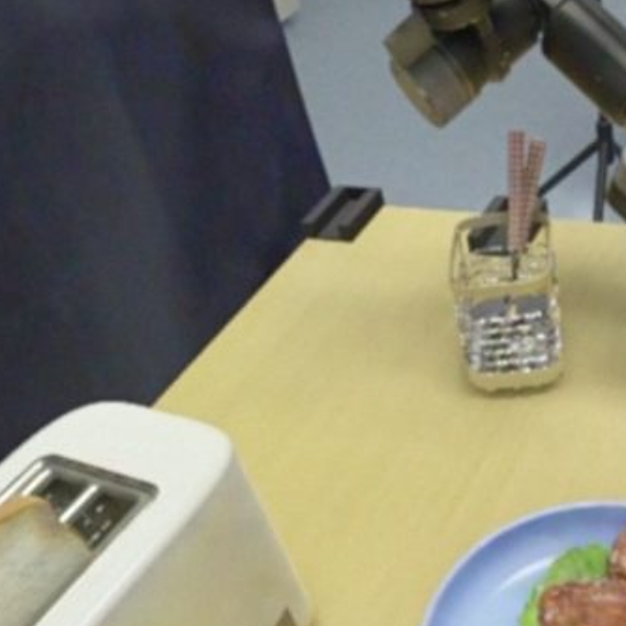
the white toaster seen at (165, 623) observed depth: 45.4 cm
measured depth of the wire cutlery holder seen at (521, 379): 69.7 cm
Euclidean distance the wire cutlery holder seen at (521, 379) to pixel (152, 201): 137.2 cm
